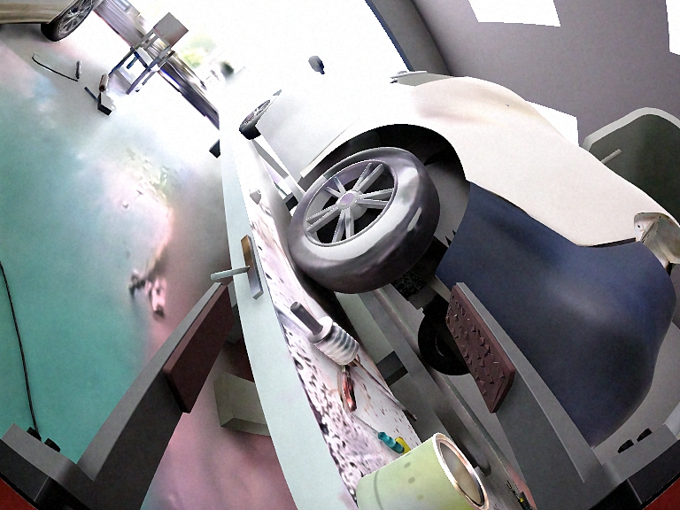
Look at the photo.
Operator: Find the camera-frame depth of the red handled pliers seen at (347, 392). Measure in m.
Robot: 0.615
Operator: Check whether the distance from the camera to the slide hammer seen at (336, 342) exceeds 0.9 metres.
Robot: Nope
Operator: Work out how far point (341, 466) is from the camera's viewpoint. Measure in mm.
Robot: 403
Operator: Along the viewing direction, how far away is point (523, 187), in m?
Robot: 0.689
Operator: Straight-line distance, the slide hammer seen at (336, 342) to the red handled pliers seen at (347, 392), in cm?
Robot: 12.2
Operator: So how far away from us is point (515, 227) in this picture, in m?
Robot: 0.636
